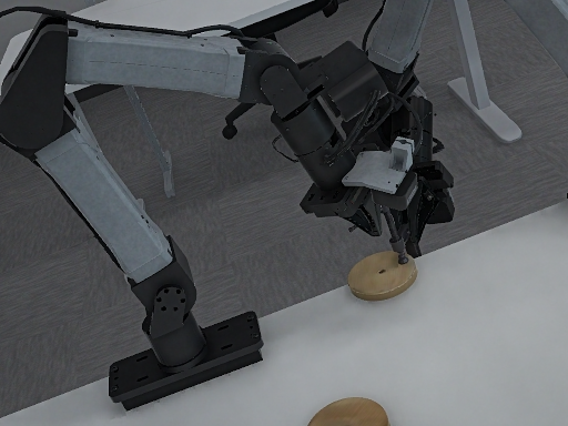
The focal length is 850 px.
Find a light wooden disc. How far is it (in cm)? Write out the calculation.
Position in the image: (374, 284)
Edges: (349, 286), (415, 264)
Size in pixels = sqrt((415 - 349)**2 + (286 - 264)**2) = 70 px
Physical size ~ 8.9 cm
Distance = focal length * physical size / size in pixels = 850 * 8.9 / 70 = 108.1 cm
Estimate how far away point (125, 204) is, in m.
0.93
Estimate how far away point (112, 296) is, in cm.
271.2
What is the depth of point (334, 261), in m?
2.48
